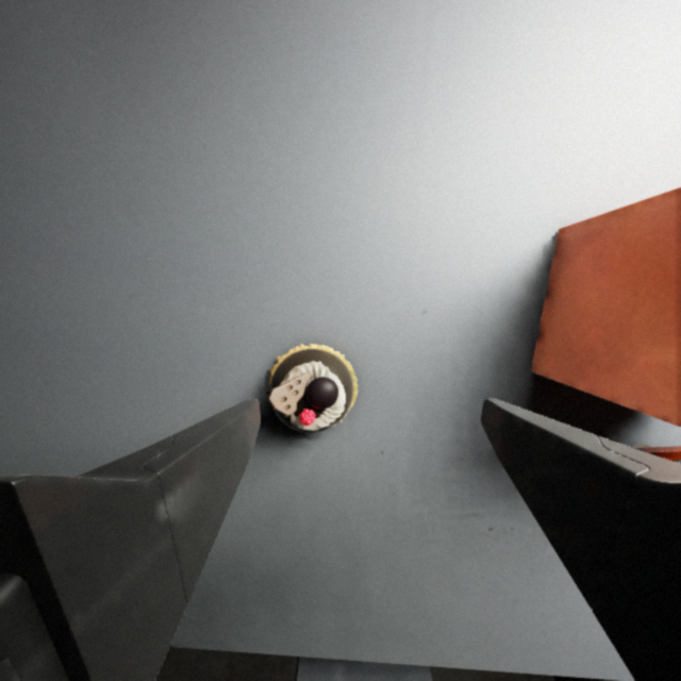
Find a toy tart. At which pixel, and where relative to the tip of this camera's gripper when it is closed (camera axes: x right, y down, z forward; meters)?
(298,378), offset (-0.035, -0.006, 0.054)

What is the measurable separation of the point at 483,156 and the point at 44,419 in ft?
1.20

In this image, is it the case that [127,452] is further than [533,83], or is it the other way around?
[127,452]

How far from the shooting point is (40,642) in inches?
1.59

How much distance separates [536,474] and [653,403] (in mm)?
94

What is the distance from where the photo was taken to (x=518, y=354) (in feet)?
0.67

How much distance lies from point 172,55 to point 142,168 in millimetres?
72

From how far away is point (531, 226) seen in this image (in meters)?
0.19

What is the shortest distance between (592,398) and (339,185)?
23.7 cm

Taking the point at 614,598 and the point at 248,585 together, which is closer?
the point at 614,598

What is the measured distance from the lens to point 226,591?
9.12 inches

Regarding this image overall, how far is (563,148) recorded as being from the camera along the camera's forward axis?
185 mm

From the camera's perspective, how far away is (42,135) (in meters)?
0.19

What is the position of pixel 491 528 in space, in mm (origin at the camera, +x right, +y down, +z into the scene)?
(118, 148, 222)

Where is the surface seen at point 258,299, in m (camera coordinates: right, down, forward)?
(-0.058, -0.029, 0.200)

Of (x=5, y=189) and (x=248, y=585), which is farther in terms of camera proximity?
(x=248, y=585)

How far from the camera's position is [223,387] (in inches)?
8.22

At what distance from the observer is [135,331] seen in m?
0.20
